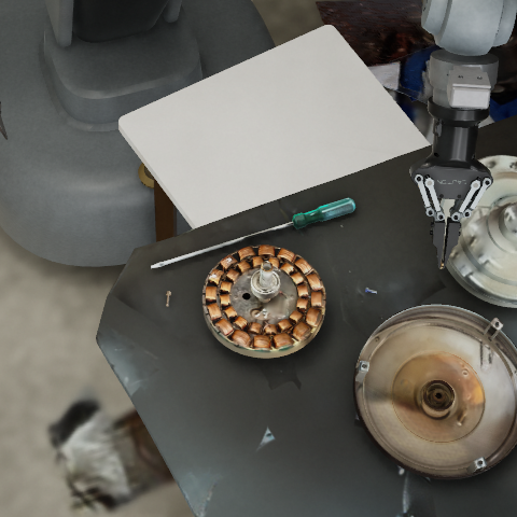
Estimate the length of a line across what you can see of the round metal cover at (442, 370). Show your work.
Actual span ≈ 20.9 cm
Opposite edges: (442, 303), (442, 479)
Span in pixels = 479 - 303 = 176 px
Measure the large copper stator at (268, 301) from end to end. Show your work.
Actual span ≈ 14.6 cm
Opposite edges: (202, 301), (326, 301)
Span in pixels = 326 - 202 = 124 px
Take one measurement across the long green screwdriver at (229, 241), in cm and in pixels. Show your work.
Actual span ≈ 26.6 cm
Opposite edges: (150, 266), (354, 203)
Span in pixels = √((354 - 150)² + (266 - 203)²) = 214 px
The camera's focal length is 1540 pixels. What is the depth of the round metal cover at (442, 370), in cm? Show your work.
Distance = focal length · actual span / span in pixels = 1540 · 20.9 / 176 = 182.9 cm
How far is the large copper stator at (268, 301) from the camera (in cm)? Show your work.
Distance = focal length · actual span / span in pixels = 1540 · 14.6 / 124 = 181.3 cm
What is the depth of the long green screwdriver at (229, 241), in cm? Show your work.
Distance = focal length · actual span / span in pixels = 1540 · 26.6 / 214 = 191.4 cm
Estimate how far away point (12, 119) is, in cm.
255.2
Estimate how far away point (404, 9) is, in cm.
286.5
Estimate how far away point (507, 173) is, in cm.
186.2
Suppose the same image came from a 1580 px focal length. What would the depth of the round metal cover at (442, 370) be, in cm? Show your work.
Distance = focal length · actual span / span in pixels = 1580 · 20.9 / 176 = 187.6 cm
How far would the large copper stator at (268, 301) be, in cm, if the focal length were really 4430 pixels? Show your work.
Distance = focal length · actual span / span in pixels = 4430 · 14.6 / 124 = 521.6 cm
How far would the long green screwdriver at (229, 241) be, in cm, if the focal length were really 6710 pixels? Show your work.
Distance = focal length · actual span / span in pixels = 6710 · 26.6 / 214 = 834.0 cm
